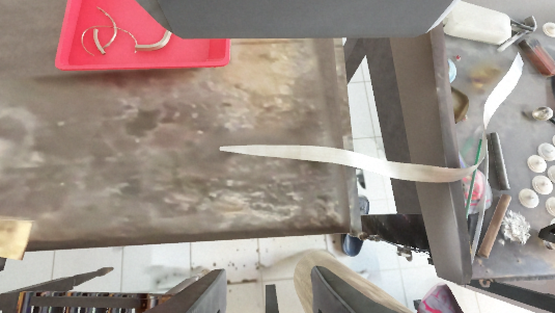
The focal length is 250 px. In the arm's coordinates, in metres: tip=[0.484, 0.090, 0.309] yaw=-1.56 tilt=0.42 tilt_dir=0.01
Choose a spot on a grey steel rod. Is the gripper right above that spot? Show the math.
Grey steel rod: at (499, 161)
Where the gripper would land: (267, 235)
Gap right in the image: about 0.349 m
Gap up in the image: about 0.107 m
Image right, in the arm's axes = (cos(yaw), sin(yaw)) = (cos(-1.56), sin(-1.56)) = (0.011, -1.000)
Image up, in the arm's axes = (-sin(yaw), cos(yaw)) = (1.000, 0.011)
Move = gap right * image right + gap up * image up = 0.349 * (0.011, -1.000) + 0.107 * (1.000, 0.011) = (0.111, -0.348) m
New position = tip + move = (0.484, 0.090) + (0.111, -0.348) = (0.595, -0.258) m
Length of the move = sqrt(0.111^2 + (-0.348)^2) = 0.365 m
Lined up (within 0.02 m)? 0.365 >= 0.02, so no
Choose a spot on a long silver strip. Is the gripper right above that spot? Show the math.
Long silver strip: at (310, 152)
Where the gripper would land: (267, 235)
Gap right in the image: about 0.058 m
Gap up in the image: about 0.109 m
Image right, in the arm's axes = (cos(yaw), sin(yaw)) = (cos(-1.56), sin(-1.56)) = (0.011, -1.000)
Image up, in the arm's axes = (-sin(yaw), cos(yaw)) = (1.000, 0.011)
Move = gap right * image right + gap up * image up = 0.058 * (0.011, -1.000) + 0.109 * (1.000, 0.011) = (0.110, -0.057) m
New position = tip + move = (0.484, 0.090) + (0.110, -0.057) = (0.594, 0.033) m
Length of the move = sqrt(0.110^2 + (-0.057)^2) = 0.124 m
Lined up (within 0.02 m)? 0.124 >= 0.02, so no
